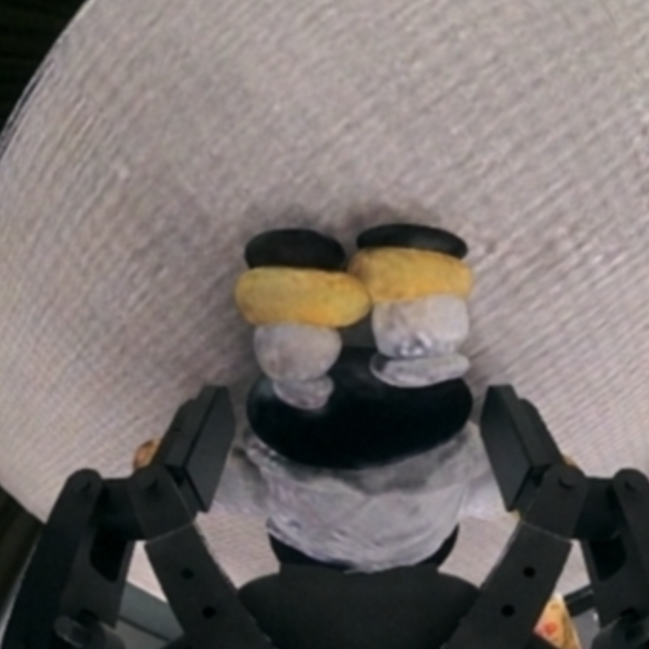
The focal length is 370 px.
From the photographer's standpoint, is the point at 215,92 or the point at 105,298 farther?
the point at 105,298

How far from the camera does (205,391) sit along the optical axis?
113 mm

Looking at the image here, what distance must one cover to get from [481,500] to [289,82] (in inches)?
6.44

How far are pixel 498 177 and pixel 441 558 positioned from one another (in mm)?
156

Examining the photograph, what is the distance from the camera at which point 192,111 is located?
0.111 meters

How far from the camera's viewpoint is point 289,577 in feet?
0.204

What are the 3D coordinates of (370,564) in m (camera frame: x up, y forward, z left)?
(-0.090, 0.119, -0.015)

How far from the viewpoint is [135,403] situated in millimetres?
183

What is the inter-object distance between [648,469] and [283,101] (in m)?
0.343

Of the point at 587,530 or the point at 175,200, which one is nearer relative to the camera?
the point at 587,530

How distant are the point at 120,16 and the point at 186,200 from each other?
0.083 m

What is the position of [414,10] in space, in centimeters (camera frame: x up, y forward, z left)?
(10.2, 8.8, -2.8)

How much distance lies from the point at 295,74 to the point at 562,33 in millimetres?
100

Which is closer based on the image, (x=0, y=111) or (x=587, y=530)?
(x=587, y=530)

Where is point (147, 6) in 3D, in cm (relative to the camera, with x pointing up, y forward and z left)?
(11.3, 9.0, 7.1)

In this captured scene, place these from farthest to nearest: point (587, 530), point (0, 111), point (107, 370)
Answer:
point (0, 111) → point (107, 370) → point (587, 530)

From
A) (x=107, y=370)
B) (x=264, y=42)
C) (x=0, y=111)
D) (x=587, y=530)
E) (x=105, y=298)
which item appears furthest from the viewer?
(x=0, y=111)

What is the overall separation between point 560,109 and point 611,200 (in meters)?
0.044

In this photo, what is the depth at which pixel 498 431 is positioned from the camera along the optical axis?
102 mm

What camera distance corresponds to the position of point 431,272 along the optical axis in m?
0.098

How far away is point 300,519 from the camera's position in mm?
115

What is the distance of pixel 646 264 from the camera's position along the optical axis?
0.123m

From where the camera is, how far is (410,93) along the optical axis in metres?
0.103
